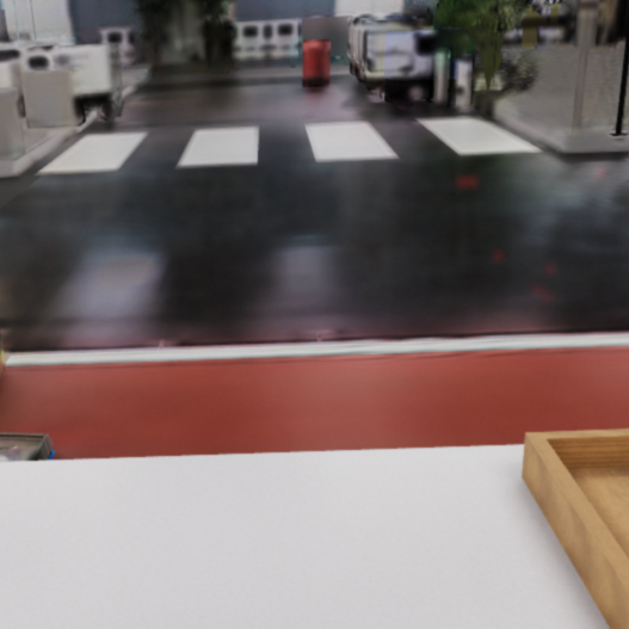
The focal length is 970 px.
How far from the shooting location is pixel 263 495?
1.578 ft

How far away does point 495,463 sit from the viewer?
514 mm

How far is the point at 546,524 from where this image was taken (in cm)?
45.5

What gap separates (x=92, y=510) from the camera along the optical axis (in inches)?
18.39

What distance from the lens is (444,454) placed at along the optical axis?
20.67 inches

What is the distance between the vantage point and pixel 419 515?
1.520ft

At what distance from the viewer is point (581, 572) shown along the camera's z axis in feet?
1.351

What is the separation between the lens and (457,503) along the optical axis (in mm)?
474

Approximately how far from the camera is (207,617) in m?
0.384
